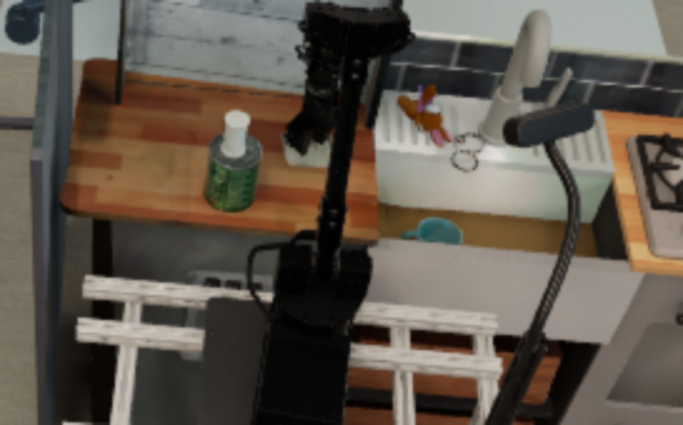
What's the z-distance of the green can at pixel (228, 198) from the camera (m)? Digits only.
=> 1.58
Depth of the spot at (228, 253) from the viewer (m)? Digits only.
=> 1.65
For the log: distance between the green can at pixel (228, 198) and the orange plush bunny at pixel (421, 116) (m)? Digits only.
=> 0.31
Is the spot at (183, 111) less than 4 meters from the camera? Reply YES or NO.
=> YES
